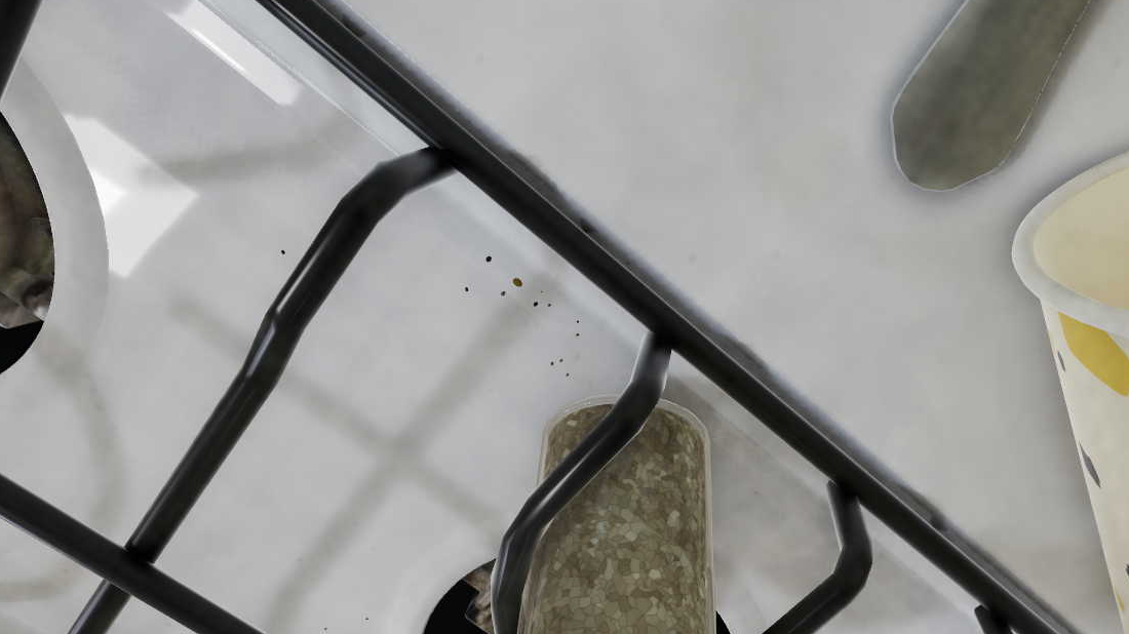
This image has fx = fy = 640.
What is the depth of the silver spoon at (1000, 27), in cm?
11.7
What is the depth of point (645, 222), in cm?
13.2
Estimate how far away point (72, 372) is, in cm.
17.3
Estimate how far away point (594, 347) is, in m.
0.17
